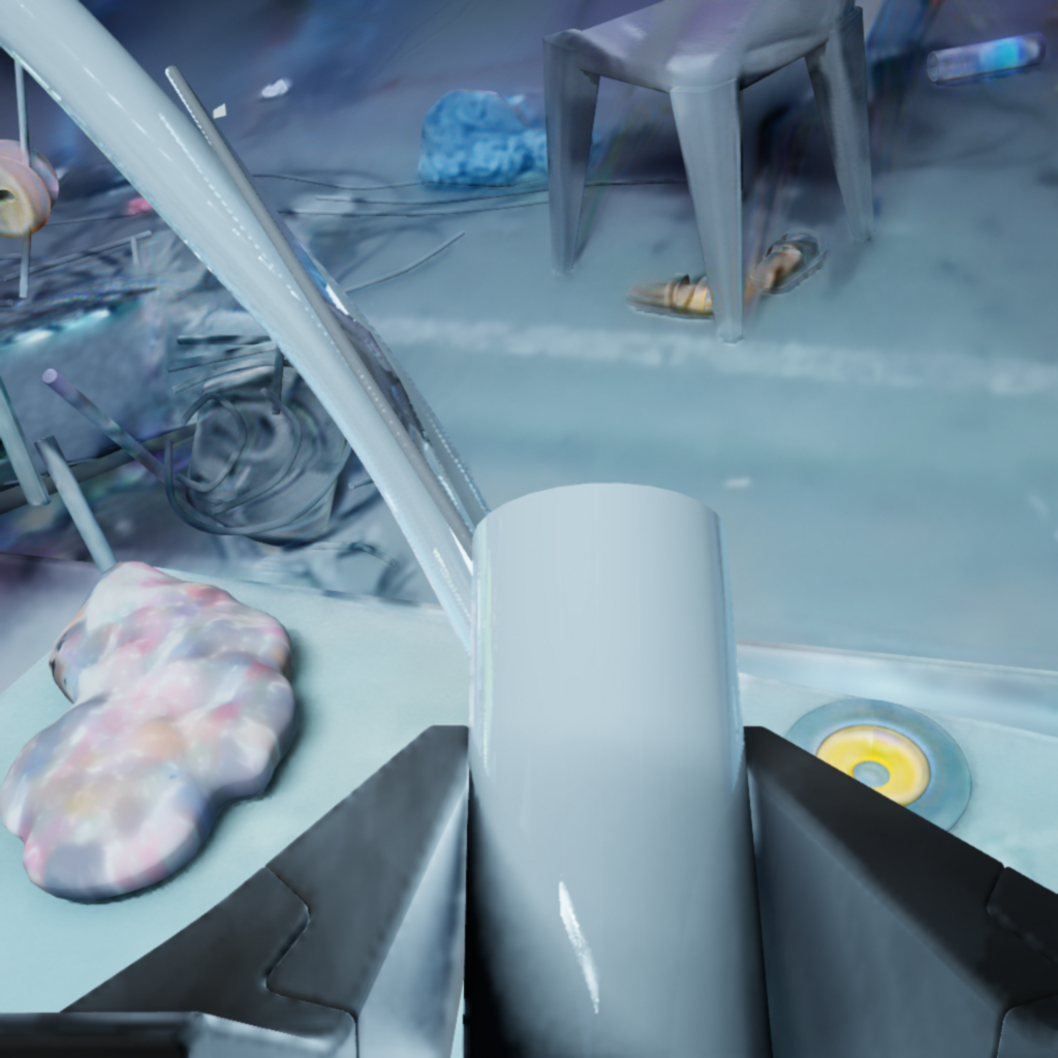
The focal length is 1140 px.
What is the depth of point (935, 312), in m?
1.83
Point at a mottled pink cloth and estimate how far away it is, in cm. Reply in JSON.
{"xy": [174, 683], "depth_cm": 55.3}
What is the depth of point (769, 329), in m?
1.87
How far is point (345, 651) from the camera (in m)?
0.62
